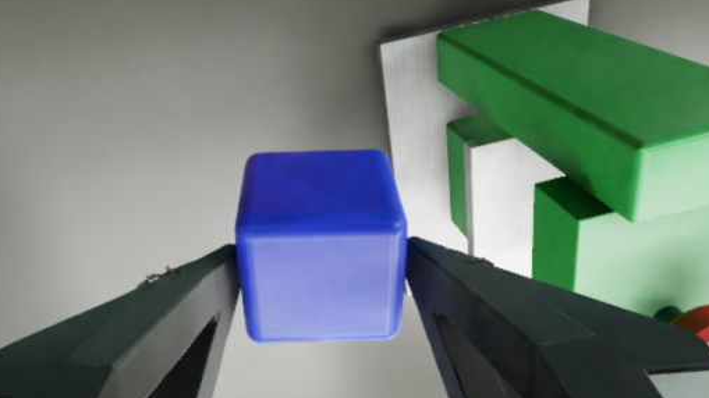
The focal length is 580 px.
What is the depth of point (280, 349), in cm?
41.0
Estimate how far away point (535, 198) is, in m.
0.223
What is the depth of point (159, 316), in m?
0.105
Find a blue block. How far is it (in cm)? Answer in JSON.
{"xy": [307, 276], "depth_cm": 14.1}
